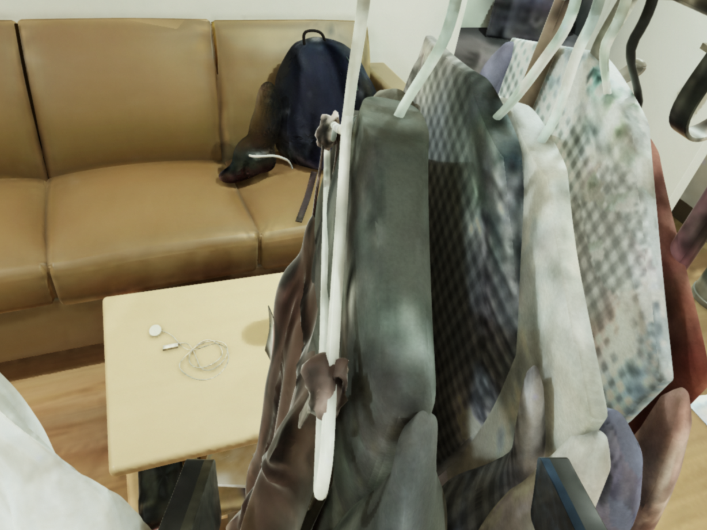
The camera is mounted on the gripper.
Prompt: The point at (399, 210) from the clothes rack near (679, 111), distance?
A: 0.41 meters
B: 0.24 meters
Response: B

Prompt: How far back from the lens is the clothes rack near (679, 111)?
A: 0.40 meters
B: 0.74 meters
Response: A

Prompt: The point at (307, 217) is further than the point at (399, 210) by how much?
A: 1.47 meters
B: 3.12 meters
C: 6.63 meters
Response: A

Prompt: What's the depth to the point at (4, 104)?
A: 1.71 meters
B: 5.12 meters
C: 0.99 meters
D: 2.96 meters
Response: A

